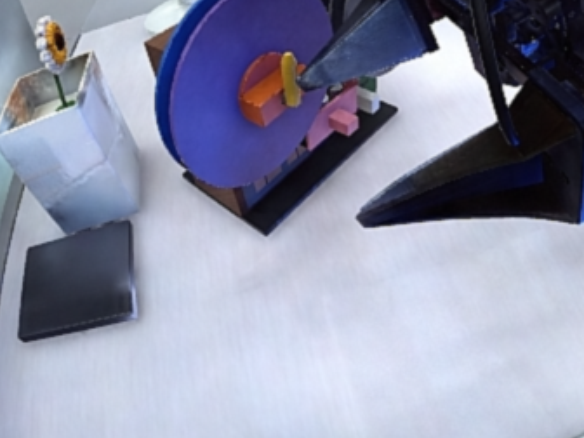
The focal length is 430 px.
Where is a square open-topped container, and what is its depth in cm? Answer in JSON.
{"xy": [42, 148], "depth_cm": 26.2}
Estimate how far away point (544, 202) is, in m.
0.152
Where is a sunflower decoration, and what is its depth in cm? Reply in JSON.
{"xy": [51, 40], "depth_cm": 24.5}
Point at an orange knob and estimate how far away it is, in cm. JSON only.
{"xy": [266, 91], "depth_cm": 22.6}
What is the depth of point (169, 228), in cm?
33.9
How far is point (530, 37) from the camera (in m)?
0.152
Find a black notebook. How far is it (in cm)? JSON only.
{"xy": [96, 282], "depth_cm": 29.1}
